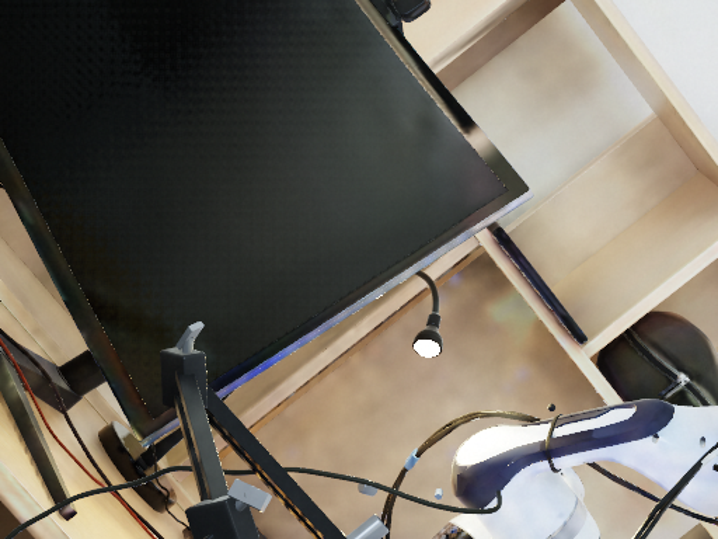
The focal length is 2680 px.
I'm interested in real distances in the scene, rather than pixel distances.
(1) How far is pixel column 682, row 525 to pixel column 492, row 243?
Solution: Straight line: 65 centimetres.
(2) How far is pixel column 470, row 136 to pixel column 197, row 242?
Solution: Straight line: 29 centimetres.
(3) How far is pixel column 595, row 223 to pixel column 459, row 388?
Solution: Straight line: 27 centimetres.
(4) Can you see whether pixel column 197, row 242 or pixel column 459, row 388 is farther from the camera?
Solution: pixel column 459, row 388
(5) Going by depth from the camera, is pixel column 492, row 243 the nearer one relative to pixel column 4, row 393?
Solution: nope
(6) What distance separates pixel column 470, row 136 from the camera?
Solution: 255 centimetres from the camera.
